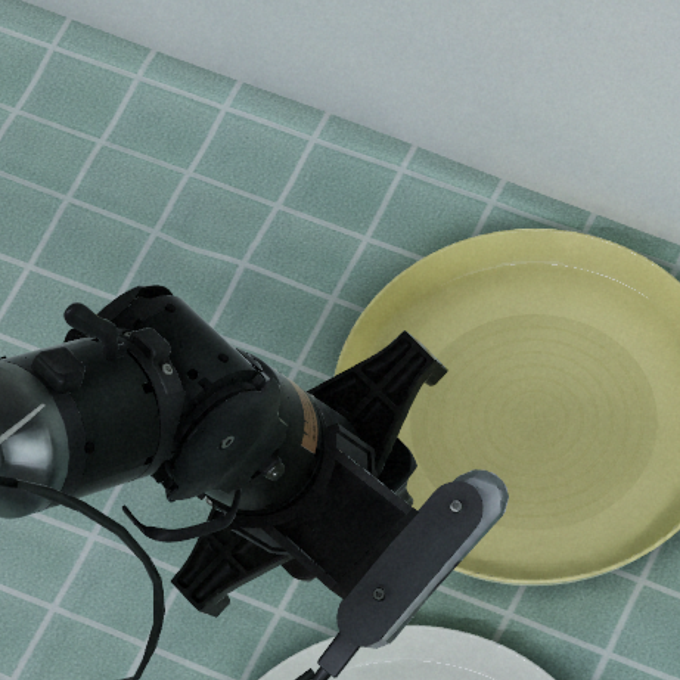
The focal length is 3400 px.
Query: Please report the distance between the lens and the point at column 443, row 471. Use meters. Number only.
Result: 1.54
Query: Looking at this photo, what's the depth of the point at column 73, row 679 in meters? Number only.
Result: 1.50
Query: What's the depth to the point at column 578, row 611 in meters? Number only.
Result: 1.51
